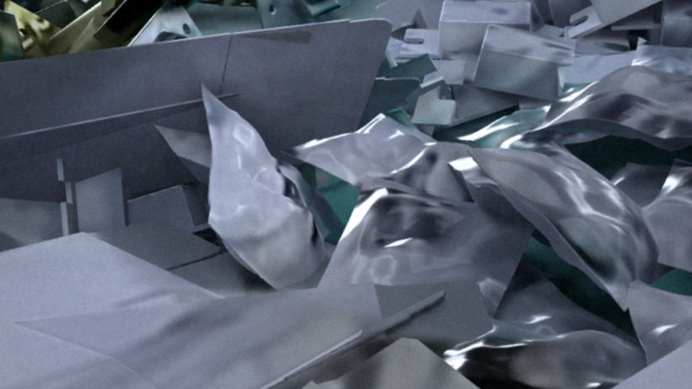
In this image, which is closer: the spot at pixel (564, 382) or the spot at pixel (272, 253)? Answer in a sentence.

In the depth comparison of the spot at pixel (564, 382) and the spot at pixel (272, 253), the closer one is the spot at pixel (564, 382).

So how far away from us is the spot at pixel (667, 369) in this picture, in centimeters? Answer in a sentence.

Relative to the camera, the spot at pixel (667, 369) sits at a depth of 21.8cm.

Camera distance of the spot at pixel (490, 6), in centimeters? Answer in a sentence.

Seen from the camera, the spot at pixel (490, 6) lies at a depth of 49.8cm.

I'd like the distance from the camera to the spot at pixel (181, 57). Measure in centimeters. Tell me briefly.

The spot at pixel (181, 57) sits 34.7cm from the camera.

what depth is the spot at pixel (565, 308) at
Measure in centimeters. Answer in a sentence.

The camera is separated from the spot at pixel (565, 308) by 31.4cm.

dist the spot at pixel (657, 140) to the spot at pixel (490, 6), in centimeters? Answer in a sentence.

distance from the spot at pixel (657, 140) to the spot at pixel (490, 6) is roughly 16.4cm

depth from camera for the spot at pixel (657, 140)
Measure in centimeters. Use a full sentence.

The camera's distance to the spot at pixel (657, 140) comes out to 34.6cm.

